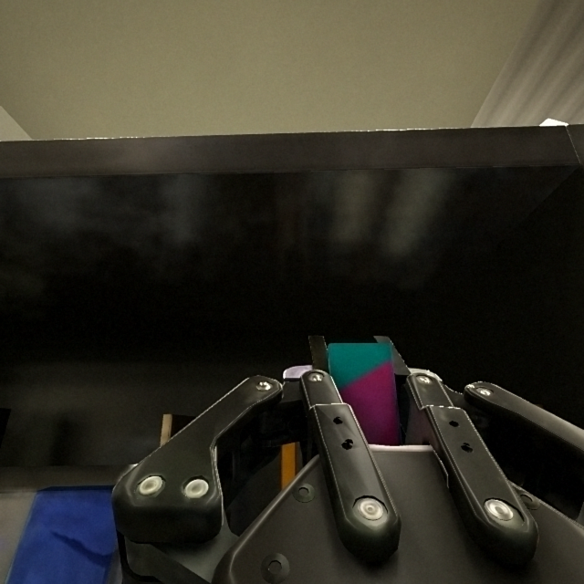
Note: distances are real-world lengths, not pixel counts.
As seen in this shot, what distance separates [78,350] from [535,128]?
0.588m

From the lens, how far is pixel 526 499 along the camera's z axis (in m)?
0.078

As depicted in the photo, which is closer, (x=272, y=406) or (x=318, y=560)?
(x=318, y=560)

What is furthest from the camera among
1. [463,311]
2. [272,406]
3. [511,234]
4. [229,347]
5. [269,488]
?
[229,347]

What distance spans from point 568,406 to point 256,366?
1.238 ft

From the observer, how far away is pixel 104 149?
18.8 cm

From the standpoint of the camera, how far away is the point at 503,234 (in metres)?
0.235

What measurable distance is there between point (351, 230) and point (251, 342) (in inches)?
12.79

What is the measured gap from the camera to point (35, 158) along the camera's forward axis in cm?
18.7

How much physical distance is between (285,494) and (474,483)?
0.133 feet

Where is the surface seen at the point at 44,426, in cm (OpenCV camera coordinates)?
(-34.4, 18.7, 48.2)

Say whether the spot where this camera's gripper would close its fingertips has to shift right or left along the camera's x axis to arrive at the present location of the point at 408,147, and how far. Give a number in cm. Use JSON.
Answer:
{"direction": "right", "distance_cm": 3.4}

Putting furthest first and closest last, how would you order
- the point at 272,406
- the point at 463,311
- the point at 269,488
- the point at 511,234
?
1. the point at 269,488
2. the point at 463,311
3. the point at 511,234
4. the point at 272,406

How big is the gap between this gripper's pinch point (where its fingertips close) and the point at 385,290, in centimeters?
17.3

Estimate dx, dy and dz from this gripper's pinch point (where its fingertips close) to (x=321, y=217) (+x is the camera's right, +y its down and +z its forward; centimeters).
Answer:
(-0.8, -7.8, 4.6)

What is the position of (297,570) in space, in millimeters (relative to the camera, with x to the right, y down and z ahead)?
(1, 49, 61)

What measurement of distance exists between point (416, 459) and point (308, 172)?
0.457 ft

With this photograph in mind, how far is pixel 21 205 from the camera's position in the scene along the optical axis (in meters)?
0.204

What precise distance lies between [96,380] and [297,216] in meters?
0.443

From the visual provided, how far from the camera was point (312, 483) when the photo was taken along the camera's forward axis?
80 mm

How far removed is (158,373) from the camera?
0.504 m

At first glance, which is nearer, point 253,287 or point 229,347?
point 253,287

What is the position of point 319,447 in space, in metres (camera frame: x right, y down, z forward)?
(0.007, 0.039, 0.086)

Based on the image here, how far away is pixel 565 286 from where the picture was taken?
185mm

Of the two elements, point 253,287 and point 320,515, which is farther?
point 253,287

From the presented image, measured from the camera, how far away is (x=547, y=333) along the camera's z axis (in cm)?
19.9

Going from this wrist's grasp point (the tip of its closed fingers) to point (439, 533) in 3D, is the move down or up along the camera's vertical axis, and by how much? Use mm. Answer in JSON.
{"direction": "down", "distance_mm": 17}
